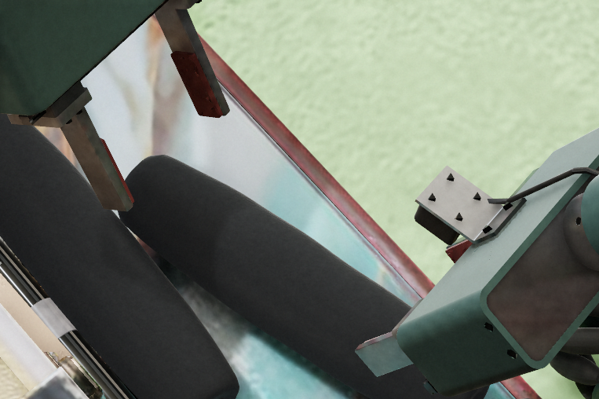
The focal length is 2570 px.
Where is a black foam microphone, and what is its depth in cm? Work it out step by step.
Pixel: (178, 351)
Edges: (58, 307), (138, 241)
Size in pixels = √((138 − 58)² + (307 − 241)²) = 104 px
Real size ≈ 5.5 cm
Distance = focal length × real size / size in pixels = 2570 × 5.5 / 104 = 135.9 cm
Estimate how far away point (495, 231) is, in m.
1.206
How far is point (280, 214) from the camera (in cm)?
143.1
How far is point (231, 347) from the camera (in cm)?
140.1
